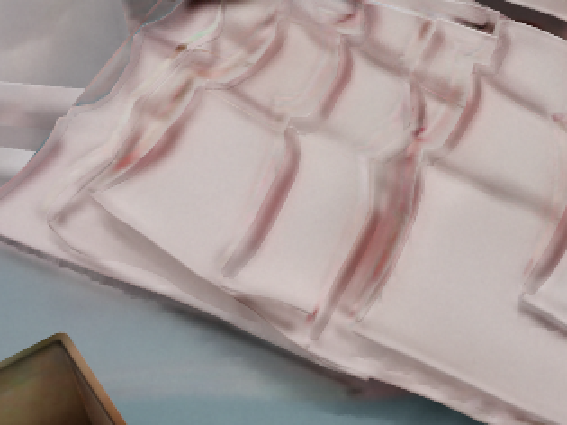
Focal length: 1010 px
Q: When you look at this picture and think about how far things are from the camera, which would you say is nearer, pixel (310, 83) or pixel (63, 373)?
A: pixel (63, 373)
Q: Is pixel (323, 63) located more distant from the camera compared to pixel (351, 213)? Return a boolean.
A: true
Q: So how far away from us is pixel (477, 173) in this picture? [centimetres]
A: 51.1
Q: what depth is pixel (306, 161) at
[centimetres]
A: 54.7
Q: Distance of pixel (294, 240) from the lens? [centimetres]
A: 52.9
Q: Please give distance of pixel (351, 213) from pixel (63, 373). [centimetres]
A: 18.0
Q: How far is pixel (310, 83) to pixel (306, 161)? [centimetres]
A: 9.4
